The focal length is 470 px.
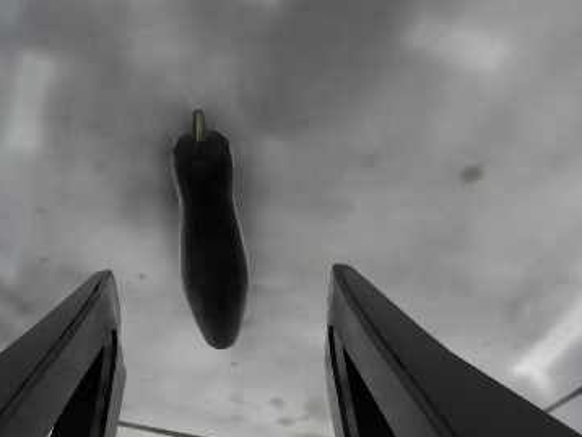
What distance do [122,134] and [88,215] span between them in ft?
0.121

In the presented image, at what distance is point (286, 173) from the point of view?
150 millimetres

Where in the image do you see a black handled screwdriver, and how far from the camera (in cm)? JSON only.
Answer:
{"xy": [205, 249], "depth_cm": 14.1}

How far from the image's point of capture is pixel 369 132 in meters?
0.142

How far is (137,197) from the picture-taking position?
0.151 metres

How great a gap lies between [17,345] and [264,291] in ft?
0.414

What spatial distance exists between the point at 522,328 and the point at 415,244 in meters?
0.075

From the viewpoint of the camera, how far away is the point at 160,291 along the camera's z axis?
184 millimetres

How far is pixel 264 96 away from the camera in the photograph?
0.130 metres

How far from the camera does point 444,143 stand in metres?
0.148

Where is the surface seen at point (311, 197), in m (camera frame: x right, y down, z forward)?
(0.005, -0.008, 0.158)

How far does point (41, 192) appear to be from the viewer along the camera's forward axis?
0.145 meters

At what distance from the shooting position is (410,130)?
0.143m

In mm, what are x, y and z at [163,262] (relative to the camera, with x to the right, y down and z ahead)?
(-49, 15, 173)
